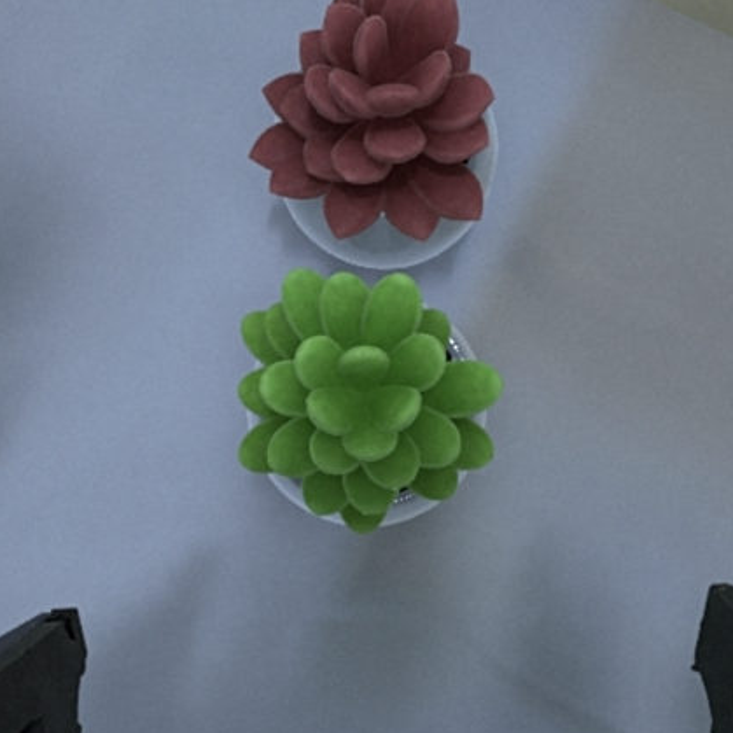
The green succulent near (376,450) appears at a camera distance of 0.127 m.
The surface at (471,453) appears at a camera distance of 0.151 m.
The surface at (338,312) appears at a camera distance of 0.144 m.
The red succulent near (382,93) appears at a camera distance of 0.141 m.
The surface at (284,303) appears at a camera distance of 0.147 m.
The surface at (303,436) appears at a camera distance of 0.143 m.
The distance between the lens and the surface at (368,163) is 0.155 m.
From the green succulent near (376,450) to the red succulent near (382,93) it is 0.076 m.
